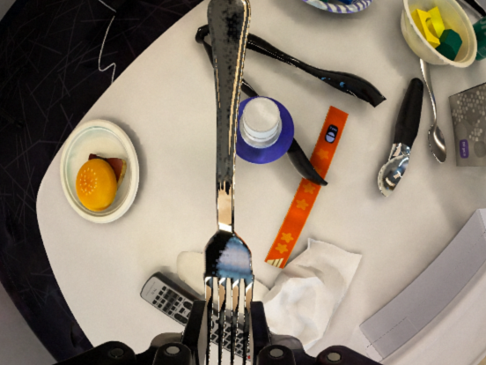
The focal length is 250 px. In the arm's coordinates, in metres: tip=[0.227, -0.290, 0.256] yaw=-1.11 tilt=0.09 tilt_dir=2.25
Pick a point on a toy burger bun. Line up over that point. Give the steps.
Toy burger bun: at (92, 196)
Where the gripper would land: (246, 225)
Error right in the picture ≈ -0.209 m
Error up in the picture ≈ 0.036 m
Picture right, in the arm's axes = (cos(yaw), sin(yaw)) = (cos(-1.11), sin(-1.11)) = (0.445, -0.896)
Picture up, in the arm's axes = (-sin(yaw), cos(yaw)) = (0.896, 0.445)
Move = error right × picture right + error up × picture up = -0.209 × (0.445, -0.896) + 0.036 × (0.896, 0.445) = (-0.061, 0.203) m
New position = tip + move = (0.227, -0.290) + (-0.061, 0.203) = (0.166, -0.087) m
Distance to move = √((-0.061)² + 0.203²) = 0.212 m
Lined up before the move (within 0.02 m)? 0.212 ≥ 0.02, so no
